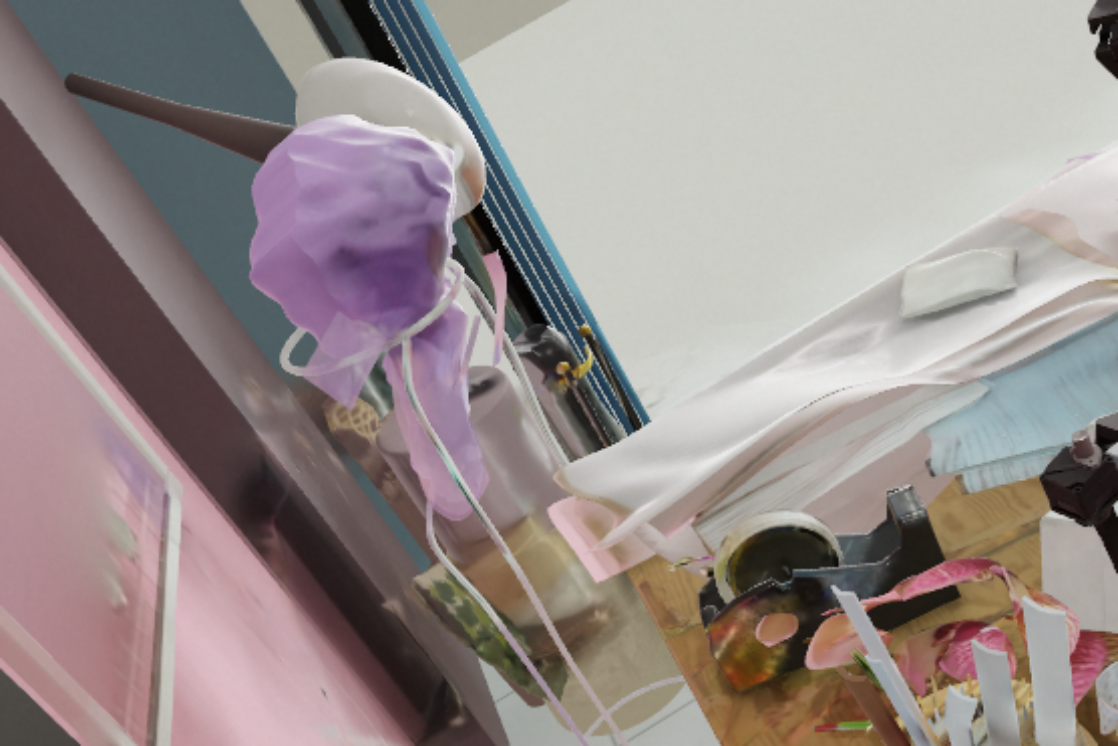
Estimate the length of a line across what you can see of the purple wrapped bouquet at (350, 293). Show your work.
True size ≈ 28.3 cm
Edge pixels: (347, 408), (357, 116)
Apparent size = √((357 - 347)² + (408 - 116)²) = 292 px
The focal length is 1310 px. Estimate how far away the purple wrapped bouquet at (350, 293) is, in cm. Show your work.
Depth = focal length × true size / apparent size = 1310 × 28.3 / 292 = 127.0 cm
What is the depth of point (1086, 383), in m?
1.02
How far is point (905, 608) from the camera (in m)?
0.93
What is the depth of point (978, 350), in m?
1.11
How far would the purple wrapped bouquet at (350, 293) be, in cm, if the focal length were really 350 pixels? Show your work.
Depth = focal length × true size / apparent size = 350 × 28.3 / 292 = 33.9 cm
